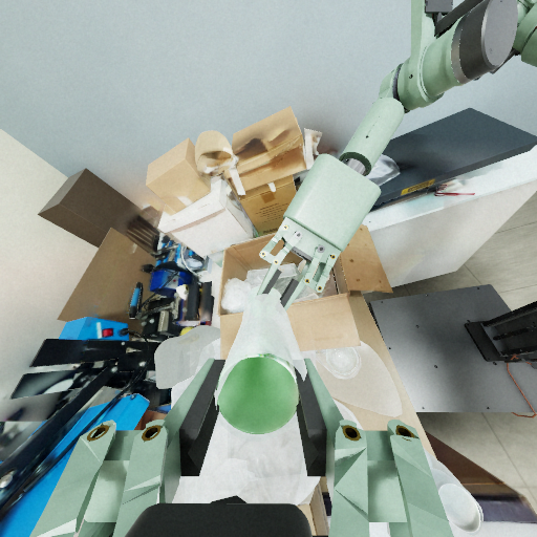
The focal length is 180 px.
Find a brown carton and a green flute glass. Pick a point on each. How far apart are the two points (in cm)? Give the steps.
Brown carton: at (273, 153), depth ≈ 57.7 cm
Green flute glass: at (257, 370), depth ≈ 16.3 cm
Offset across the image ≈ 45.6 cm
Depth offset = 57.7 − 16.3 = 41.4 cm
Distance = √(offset across the image² + depth offset²) = √(45.6² + 41.4²) = 61.6 cm
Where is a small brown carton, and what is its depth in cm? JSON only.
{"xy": [172, 169], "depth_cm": 56.3}
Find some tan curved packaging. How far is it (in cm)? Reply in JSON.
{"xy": [215, 158], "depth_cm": 62.6}
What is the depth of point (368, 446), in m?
0.07
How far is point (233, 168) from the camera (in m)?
0.61
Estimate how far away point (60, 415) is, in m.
0.42
